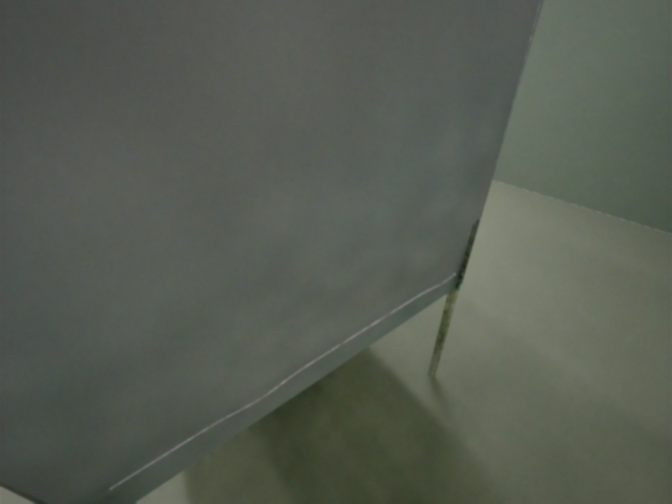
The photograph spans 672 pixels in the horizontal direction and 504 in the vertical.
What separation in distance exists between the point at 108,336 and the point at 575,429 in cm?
181.3

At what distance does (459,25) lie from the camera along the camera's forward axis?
1.829ft

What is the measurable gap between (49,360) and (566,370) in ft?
6.732

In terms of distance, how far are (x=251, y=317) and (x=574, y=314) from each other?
2139 millimetres

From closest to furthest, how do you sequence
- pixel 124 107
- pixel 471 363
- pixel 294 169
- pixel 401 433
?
pixel 124 107 < pixel 294 169 < pixel 401 433 < pixel 471 363

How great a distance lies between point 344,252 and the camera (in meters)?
0.657

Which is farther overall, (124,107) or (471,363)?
(471,363)

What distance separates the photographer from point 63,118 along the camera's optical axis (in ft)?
0.999

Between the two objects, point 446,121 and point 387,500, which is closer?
point 446,121

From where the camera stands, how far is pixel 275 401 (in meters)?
0.787

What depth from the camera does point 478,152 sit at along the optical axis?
0.800 meters

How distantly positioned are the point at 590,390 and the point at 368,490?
3.999 ft

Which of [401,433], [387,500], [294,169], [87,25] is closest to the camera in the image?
[87,25]

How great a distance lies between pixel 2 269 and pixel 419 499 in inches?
56.57

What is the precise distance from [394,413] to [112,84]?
5.084 feet

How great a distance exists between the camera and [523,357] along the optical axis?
1.623 m

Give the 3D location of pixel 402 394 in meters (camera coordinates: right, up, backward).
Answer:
(0.341, -0.727, -1.482)

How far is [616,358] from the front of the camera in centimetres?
159.5

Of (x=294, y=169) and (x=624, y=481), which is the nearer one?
(x=294, y=169)

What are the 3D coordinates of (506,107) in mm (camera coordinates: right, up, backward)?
(459, 388, -780)

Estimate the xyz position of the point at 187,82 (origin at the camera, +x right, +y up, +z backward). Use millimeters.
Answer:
(-180, 205, -351)

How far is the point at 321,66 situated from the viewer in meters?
0.438

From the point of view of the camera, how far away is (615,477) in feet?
3.844
